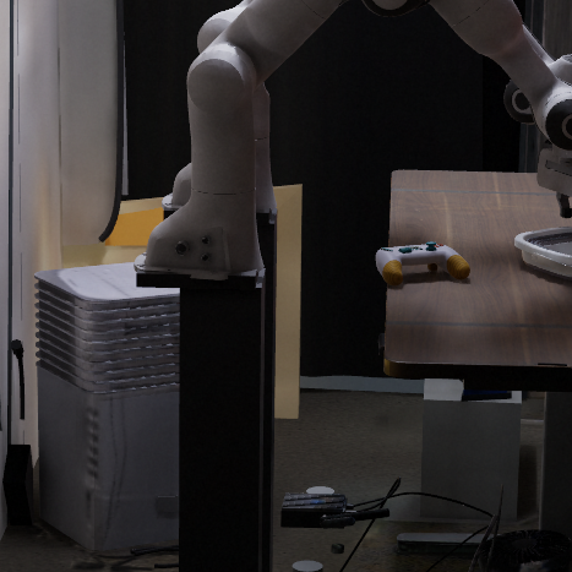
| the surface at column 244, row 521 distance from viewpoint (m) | 3.92 |
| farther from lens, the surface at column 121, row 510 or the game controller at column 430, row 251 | surface at column 121, row 510 |
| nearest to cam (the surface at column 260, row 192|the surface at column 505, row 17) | surface at column 505, row 17 |
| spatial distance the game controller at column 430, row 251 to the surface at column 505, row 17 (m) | 0.44 |
